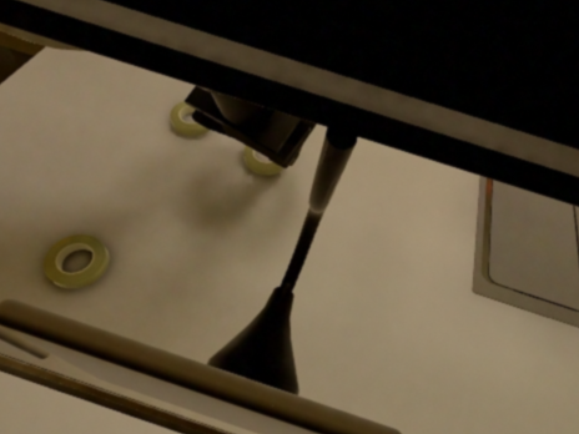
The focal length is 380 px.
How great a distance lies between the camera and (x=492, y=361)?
348mm

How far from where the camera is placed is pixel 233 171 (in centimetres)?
45.0

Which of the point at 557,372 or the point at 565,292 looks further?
the point at 565,292

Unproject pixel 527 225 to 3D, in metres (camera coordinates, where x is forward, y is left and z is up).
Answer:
(0.441, -0.292, -0.011)

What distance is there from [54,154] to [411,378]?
44.2 centimetres

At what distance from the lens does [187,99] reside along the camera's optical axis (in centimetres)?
36.4

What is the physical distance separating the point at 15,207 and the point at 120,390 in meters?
0.220

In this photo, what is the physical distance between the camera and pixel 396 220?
1.414ft

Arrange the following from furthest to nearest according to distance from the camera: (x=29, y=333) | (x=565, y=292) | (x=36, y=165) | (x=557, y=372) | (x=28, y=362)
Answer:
(x=36, y=165), (x=565, y=292), (x=557, y=372), (x=28, y=362), (x=29, y=333)

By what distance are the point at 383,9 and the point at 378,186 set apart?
418mm

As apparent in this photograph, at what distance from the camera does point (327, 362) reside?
33.7cm

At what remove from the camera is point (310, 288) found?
376 mm

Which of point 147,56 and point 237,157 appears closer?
point 147,56

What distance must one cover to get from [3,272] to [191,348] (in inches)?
7.35

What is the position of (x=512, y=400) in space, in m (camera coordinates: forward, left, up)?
(0.329, -0.208, -0.171)

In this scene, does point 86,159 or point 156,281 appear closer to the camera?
point 156,281

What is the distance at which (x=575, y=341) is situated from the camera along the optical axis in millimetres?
366

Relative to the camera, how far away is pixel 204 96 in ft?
1.189

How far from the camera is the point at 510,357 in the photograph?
0.351 meters

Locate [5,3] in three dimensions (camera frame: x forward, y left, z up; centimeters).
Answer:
(12.9, 8.8, 6.6)

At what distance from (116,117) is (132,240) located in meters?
0.175

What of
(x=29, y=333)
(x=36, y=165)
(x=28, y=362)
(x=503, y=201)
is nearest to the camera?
(x=29, y=333)

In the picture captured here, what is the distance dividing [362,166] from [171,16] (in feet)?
1.397
